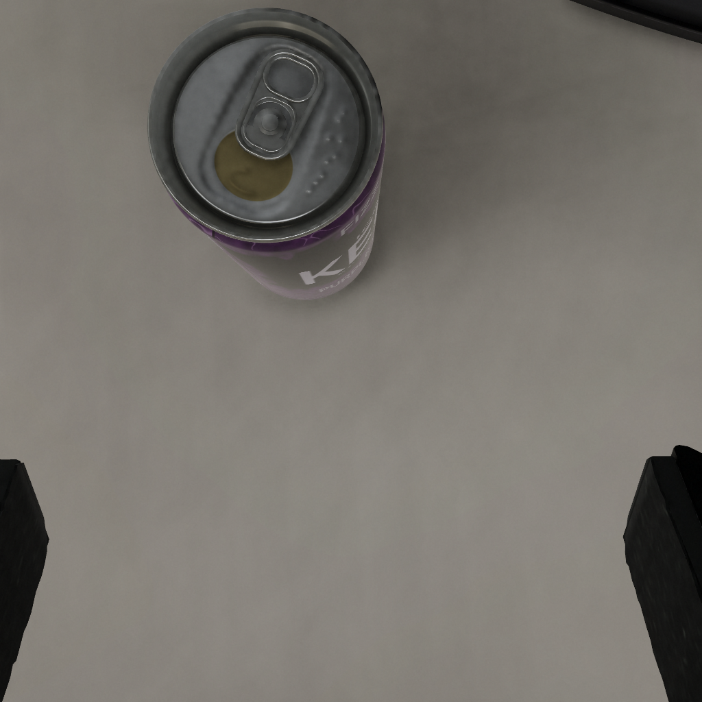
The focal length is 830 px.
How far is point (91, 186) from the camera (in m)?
0.345
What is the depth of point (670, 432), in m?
0.341
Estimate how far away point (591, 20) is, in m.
0.345
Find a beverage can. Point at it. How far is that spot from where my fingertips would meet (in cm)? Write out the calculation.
Where the fingertips would meet: at (336, 492), depth ≈ 13.6 cm
Beverage can: at (264, 106), depth ≈ 19.5 cm
Ahead = object depth − fingertip depth = 19.5 − 13.6 = 5.9 cm
Right of the fingertips ≈ -1.8 cm
Down from the fingertips ≈ -8.1 cm
Straight-line distance = √(ahead² + right² + down²) = √(5.9² + (-1.8)² + (-8.1)²) = 10.2 cm
